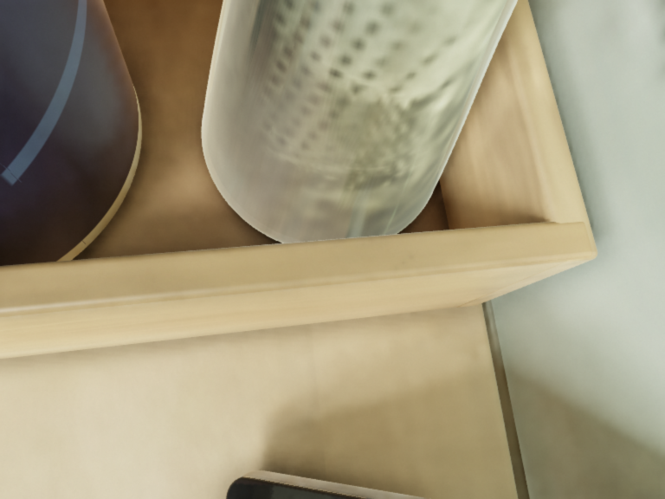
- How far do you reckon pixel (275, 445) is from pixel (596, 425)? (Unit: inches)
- 2.8 in
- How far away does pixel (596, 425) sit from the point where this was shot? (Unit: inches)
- 4.1 in
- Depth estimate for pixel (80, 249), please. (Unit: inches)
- 4.5 in
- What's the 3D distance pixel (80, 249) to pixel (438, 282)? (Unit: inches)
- 3.2 in
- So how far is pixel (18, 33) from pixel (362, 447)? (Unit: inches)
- 4.2 in
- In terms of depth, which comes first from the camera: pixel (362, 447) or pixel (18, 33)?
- pixel (18, 33)
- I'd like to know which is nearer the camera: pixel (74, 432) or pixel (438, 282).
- pixel (438, 282)
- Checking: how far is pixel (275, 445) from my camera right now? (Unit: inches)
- 4.8 in
